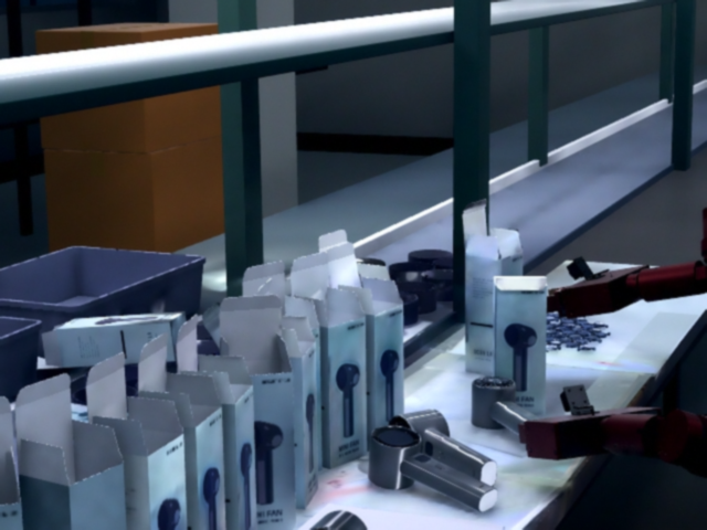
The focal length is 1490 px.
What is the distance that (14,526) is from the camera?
4.029 feet

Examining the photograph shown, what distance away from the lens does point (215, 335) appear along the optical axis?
7.155ft

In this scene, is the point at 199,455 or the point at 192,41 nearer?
the point at 199,455

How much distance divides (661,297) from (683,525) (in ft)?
5.598

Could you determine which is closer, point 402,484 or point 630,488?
point 402,484

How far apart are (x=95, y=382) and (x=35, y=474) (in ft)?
0.367

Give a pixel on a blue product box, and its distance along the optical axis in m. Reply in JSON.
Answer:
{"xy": [519, 293], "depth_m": 1.995}

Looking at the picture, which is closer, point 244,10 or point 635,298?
point 635,298

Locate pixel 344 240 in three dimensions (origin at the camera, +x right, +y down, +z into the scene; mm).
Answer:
(-13, -34, 2012)

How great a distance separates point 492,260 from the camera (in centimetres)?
217.8

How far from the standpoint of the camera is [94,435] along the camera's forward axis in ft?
4.363

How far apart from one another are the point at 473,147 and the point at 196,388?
1.094 metres

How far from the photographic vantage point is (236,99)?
2.572 m

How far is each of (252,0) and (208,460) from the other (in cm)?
130.5

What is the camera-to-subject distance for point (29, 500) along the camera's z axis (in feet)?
4.242

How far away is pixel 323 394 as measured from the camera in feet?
5.938

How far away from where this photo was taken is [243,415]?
151.9 cm

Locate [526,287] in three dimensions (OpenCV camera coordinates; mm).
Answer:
(231, 30, 1991)
